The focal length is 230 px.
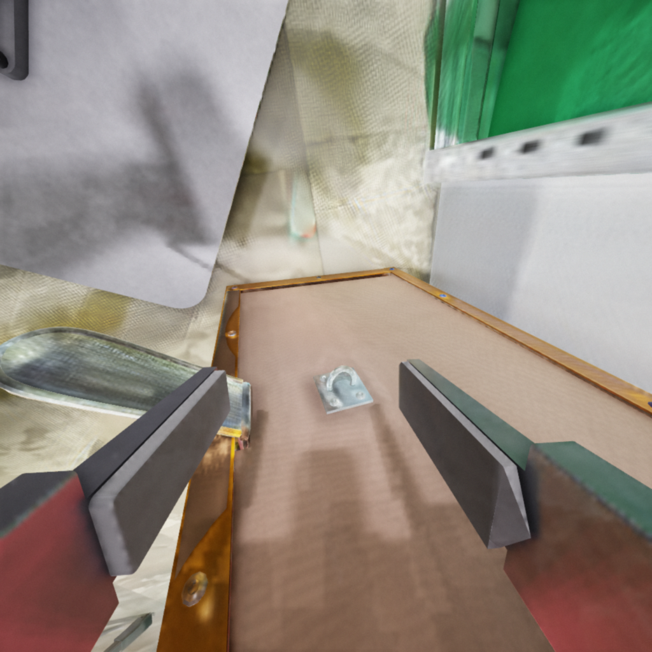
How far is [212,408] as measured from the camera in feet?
0.203

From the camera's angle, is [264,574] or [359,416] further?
[359,416]

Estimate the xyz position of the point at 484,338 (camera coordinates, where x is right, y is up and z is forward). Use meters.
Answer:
(0.129, -0.010, 0.189)

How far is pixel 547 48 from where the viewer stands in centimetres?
18.4

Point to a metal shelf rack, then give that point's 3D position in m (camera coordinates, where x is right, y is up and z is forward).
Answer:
(558, 156), at (0.175, 0.128, 0.176)

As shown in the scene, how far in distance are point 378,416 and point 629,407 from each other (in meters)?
0.138

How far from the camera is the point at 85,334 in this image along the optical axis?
0.330ft

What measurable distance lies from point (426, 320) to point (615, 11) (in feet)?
0.709

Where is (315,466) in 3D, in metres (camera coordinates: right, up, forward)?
(-0.005, -0.062, 0.103)

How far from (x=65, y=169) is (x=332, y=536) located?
1.044 feet

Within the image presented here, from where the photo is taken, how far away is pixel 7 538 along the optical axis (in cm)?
2.3

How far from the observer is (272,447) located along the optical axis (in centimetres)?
11.1

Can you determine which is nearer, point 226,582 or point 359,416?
point 226,582

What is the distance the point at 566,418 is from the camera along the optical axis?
0.122m

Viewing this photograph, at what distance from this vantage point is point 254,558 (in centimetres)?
7.7

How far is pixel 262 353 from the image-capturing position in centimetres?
17.7

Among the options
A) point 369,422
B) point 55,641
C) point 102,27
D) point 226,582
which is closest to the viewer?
point 55,641

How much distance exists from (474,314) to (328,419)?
17.9 centimetres
